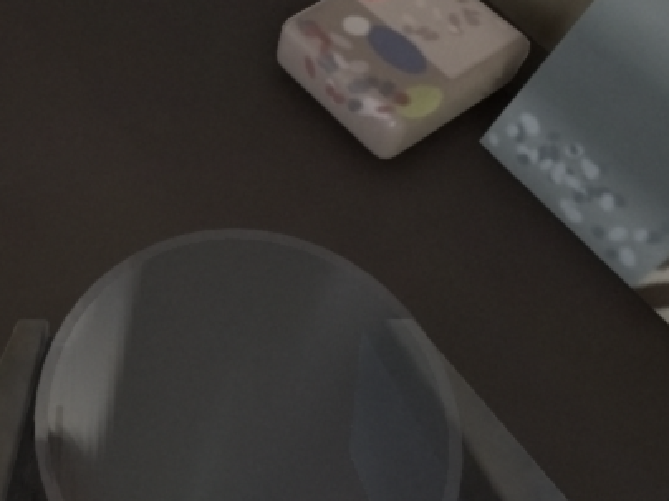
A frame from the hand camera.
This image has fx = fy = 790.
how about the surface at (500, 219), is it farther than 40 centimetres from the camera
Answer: no
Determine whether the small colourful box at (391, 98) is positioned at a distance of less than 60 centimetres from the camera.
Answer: yes
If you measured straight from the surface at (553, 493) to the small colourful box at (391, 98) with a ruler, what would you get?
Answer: Around 17.9 centimetres, point to point.
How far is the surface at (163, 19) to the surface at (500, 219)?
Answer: My estimate is 12.9 centimetres.
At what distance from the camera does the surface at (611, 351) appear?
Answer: 24.1 centimetres, roughly.
